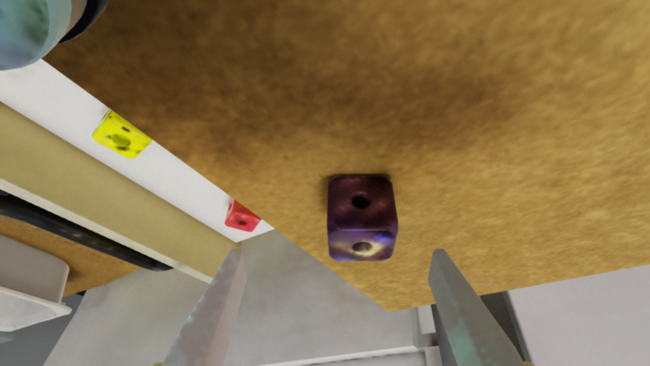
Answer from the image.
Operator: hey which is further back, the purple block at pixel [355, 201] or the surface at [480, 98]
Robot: The purple block at pixel [355, 201].
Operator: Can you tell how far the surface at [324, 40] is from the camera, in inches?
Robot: 5.2 in.
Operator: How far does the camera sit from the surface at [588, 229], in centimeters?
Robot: 23.1 cm.
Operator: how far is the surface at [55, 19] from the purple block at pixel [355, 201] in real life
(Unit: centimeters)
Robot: 14.0 cm.
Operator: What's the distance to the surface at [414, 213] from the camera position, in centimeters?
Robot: 21.9 cm.
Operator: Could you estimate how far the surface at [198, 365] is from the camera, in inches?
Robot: 3.7 in.
